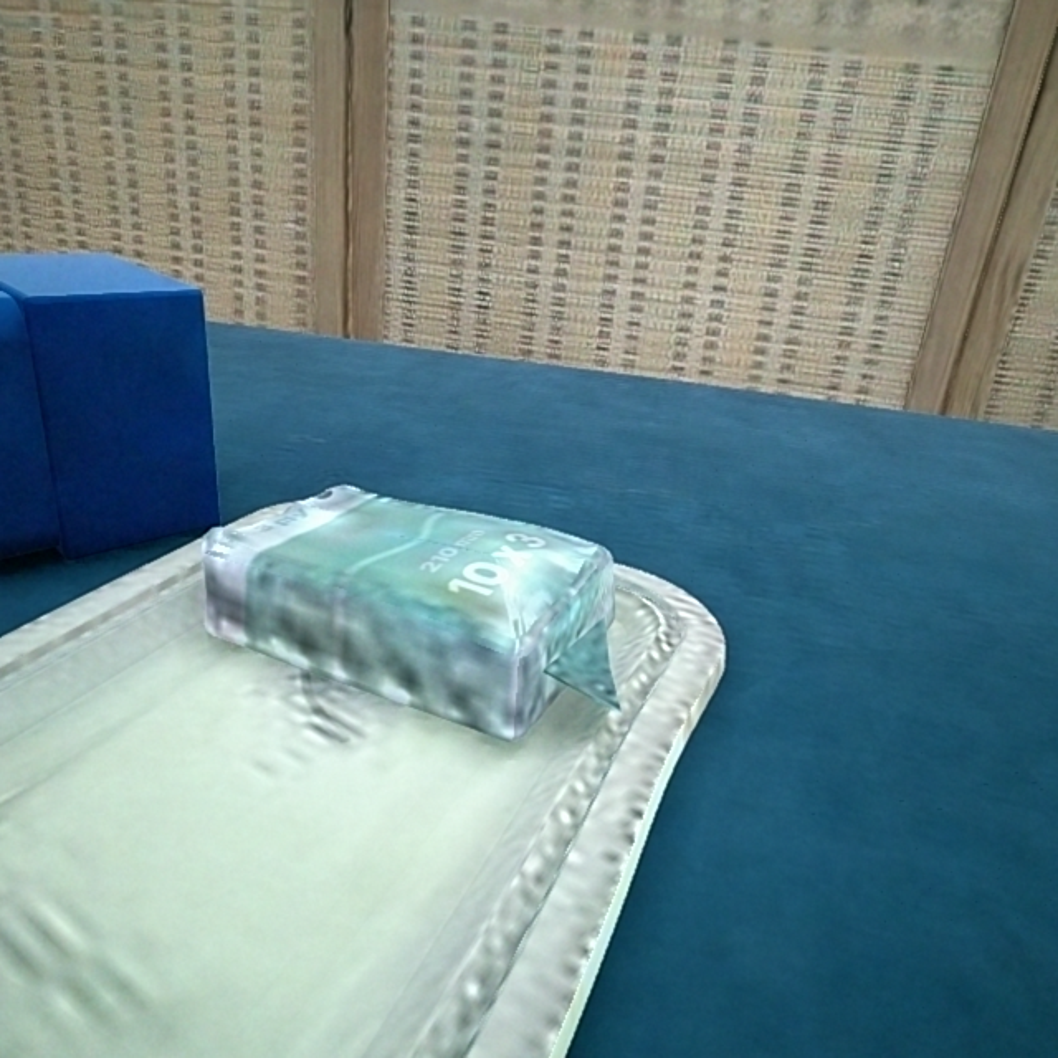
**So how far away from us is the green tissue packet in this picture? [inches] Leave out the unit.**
6

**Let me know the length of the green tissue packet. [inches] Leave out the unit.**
3

